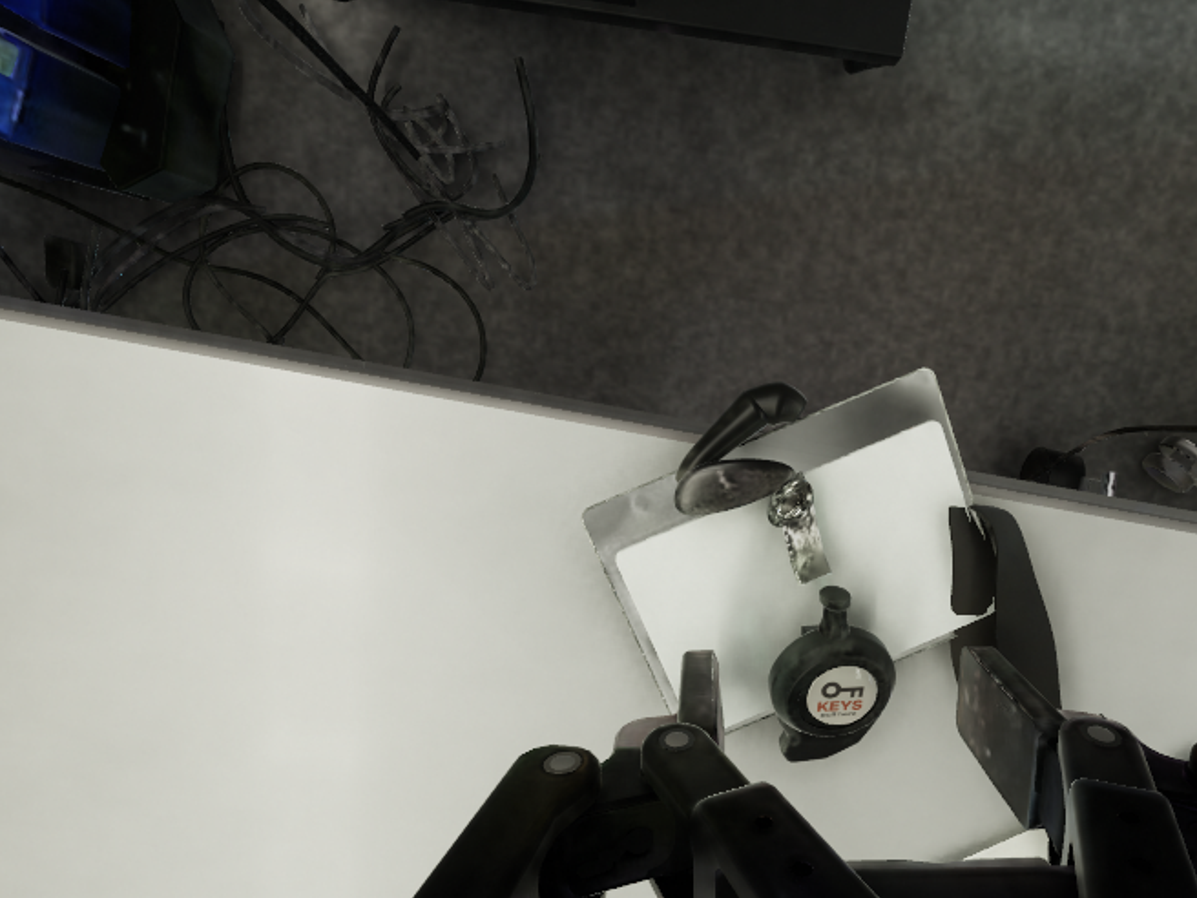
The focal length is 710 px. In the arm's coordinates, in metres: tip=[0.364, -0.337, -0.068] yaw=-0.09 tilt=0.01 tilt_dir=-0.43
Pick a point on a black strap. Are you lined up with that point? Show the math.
Black strap: pixel (1030, 637)
Where the gripper would land: (824, 667)
Gap right in the picture ≈ 0.054 m
Gap up in the picture ≈ 0.004 m
Picture right, in the arm's axes = (cos(yaw), sin(yaw)) = (cos(-0.09), sin(-0.09)) = (0.996, -0.090)
Picture up, in the arm's axes = (-sin(yaw), cos(yaw)) = (0.090, 0.996)
Move = gap right × picture right + gap up × picture up = 0.054 × (0.996, -0.090) + 0.004 × (0.090, 0.996) = (0.054, -0.001) m
New position = tip + move = (0.364, -0.337) + (0.054, -0.001) = (0.418, -0.338) m
Distance to move = √(0.054² + (-0.001)²) = 0.054 m
Lined up (within 0.02 m)? 0.054 ≥ 0.02, so no
